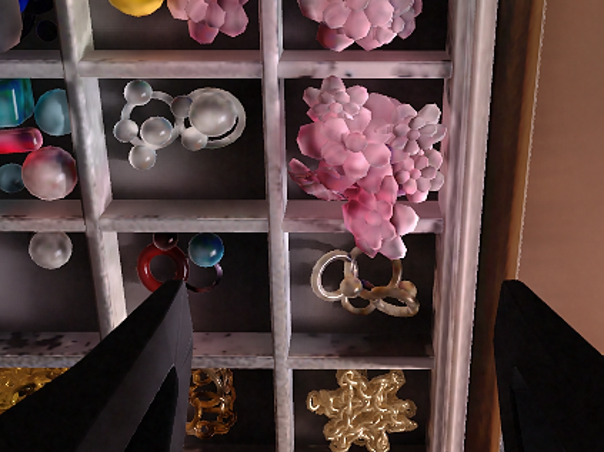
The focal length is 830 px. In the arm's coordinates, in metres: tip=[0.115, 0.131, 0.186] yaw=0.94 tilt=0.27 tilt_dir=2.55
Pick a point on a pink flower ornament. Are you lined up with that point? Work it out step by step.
Pink flower ornament: pixel (373, 161)
Spot straight below the gripper: (345, 153)
Error right in the picture ≈ 0.008 m
Error up in the picture ≈ -0.002 m
Picture right, in the arm's axes = (cos(yaw), sin(yaw)) = (cos(0.94), sin(0.94)) = (0.590, 0.808)
Picture up, in the arm's axes = (-sin(yaw), cos(yaw)) = (-0.808, 0.590)
Move = error right · picture right + error up · picture up = 0.008 · (0.590, 0.808) + (-0.002) · (-0.808, 0.590) = (0.006, 0.005) m
Target = tip + move = (0.115, 0.131) + (0.006, 0.005) = (0.121, 0.136) m
Distance to move = √(0.006² + 0.005²) = 0.008 m
Lined up (within 0.02 m)? 0.008 < 0.02, so yes
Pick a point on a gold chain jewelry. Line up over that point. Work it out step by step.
Gold chain jewelry: pixel (349, 418)
Spot straight below the gripper: (345, 153)
Error right in the picture ≈ 0.002 m
Error up in the picture ≈ -0.095 m
Picture right, in the arm's axes = (cos(yaw), sin(yaw)) = (cos(0.94), sin(0.94)) = (0.590, 0.808)
Picture up, in the arm's axes = (-sin(yaw), cos(yaw)) = (-0.808, 0.590)
Move = error right · picture right + error up · picture up = 0.002 · (0.590, 0.808) + (-0.095) · (-0.808, 0.590) = (0.078, -0.054) m
Target = tip + move = (0.115, 0.131) + (0.078, -0.054) = (0.193, 0.077) m
Distance to move = √(0.078² + (-0.054)²) = 0.095 m
Lined up before moving (within 0.02 m)? 0.095 ≥ 0.02, so no
